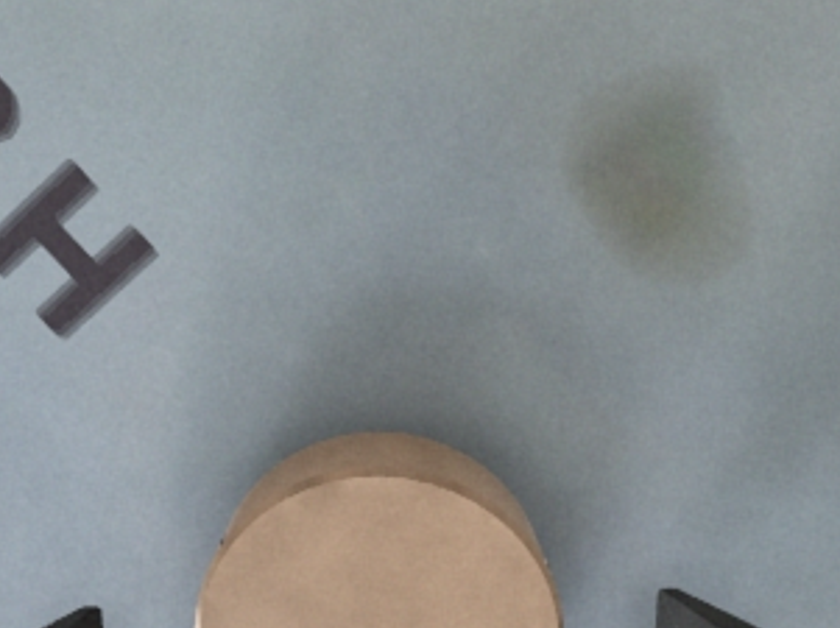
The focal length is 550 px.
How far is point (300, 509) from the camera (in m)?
0.082
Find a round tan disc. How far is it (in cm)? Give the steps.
Position in the image: (330, 609)
Edges: (198, 594), (558, 594)
Size in the image = 558 - 198 = 360 px
Actual size ≈ 5.4 cm
Distance = focal length × actual size / size in the image = 550 × 5.4 / 360 = 8.2 cm
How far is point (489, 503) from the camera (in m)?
0.082
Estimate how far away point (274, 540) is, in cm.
8.2
